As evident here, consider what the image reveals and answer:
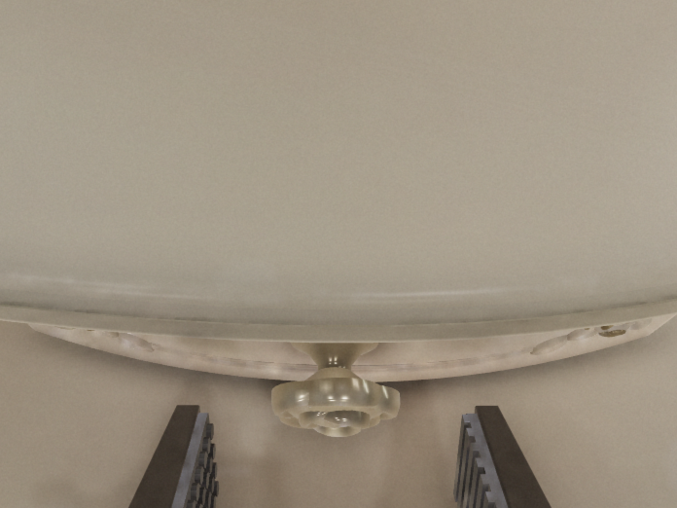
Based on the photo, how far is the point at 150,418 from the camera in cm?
17.1

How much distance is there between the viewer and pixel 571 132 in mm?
107

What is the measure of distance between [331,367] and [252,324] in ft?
0.147

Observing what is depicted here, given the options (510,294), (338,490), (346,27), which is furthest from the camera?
(338,490)

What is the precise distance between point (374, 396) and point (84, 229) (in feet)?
0.208

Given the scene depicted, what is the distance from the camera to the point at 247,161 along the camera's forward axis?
103mm

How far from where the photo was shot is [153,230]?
9.7cm

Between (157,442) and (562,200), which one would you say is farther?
(157,442)

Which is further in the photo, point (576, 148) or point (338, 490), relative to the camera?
point (338, 490)

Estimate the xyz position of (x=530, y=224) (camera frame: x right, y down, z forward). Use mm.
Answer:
(30, -5, 99)

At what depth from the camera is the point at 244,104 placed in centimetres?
10.8

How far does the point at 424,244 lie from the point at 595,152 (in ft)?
0.111

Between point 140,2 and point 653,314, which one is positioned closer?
point 653,314

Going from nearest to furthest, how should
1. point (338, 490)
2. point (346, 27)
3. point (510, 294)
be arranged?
point (510, 294), point (346, 27), point (338, 490)

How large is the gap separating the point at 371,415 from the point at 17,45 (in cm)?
9.8

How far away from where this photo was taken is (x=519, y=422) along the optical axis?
17.2 cm

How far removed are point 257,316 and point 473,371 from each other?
0.310 ft

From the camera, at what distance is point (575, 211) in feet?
0.327

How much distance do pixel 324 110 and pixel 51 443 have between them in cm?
12.1

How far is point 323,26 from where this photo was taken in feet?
0.383

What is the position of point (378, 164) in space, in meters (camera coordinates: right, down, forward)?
(0.007, -0.014, 0.103)

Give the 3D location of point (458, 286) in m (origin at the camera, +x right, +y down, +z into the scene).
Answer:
(0.018, 0.005, 0.094)

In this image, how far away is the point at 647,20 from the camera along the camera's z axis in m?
0.118
